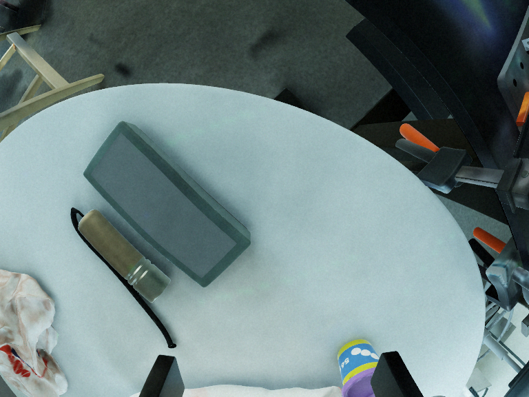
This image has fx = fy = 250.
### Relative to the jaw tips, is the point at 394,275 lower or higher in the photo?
In the photo, the point at 394,275 appears higher than the jaw tips.

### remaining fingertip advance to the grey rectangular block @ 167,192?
Estimated 78 mm.

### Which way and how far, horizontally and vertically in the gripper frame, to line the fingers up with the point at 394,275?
The sideways and vertical offset from the gripper's axis to the point at 394,275 is 115 mm to the right and 28 mm down.

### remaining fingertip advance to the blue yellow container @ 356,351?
Estimated 90 mm.

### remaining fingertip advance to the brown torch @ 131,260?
Estimated 84 mm.

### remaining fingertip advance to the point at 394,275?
Estimated 111 mm.

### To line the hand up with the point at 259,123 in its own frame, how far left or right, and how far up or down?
In the tool frame, pointing the fingers straight at the point at 259,123 calls for a shift of 9 mm to the left and 101 mm up.

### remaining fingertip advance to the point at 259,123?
Estimated 111 mm.

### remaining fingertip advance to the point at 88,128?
Estimated 107 mm.

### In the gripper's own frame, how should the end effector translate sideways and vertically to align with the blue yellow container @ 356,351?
Shift 83 mm to the right and 101 mm down.

